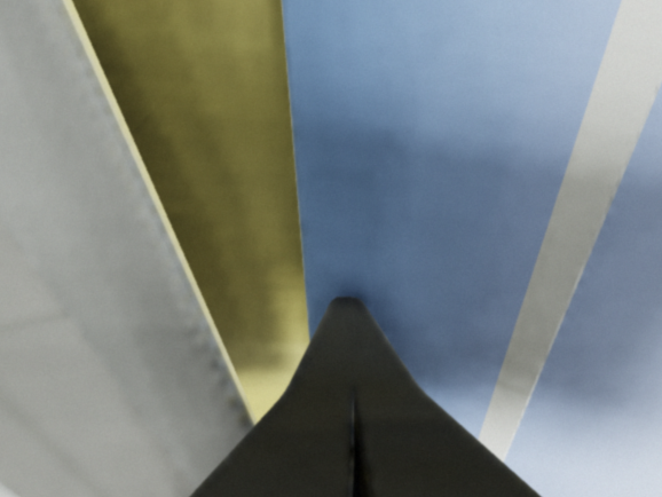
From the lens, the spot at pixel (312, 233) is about 10.3 cm away.
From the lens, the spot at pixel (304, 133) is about 8.9 cm away.
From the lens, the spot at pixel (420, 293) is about 10.6 cm away.
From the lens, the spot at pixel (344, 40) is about 7.7 cm away.
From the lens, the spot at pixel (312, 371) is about 8.5 cm away.
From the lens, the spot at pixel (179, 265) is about 6.3 cm away.
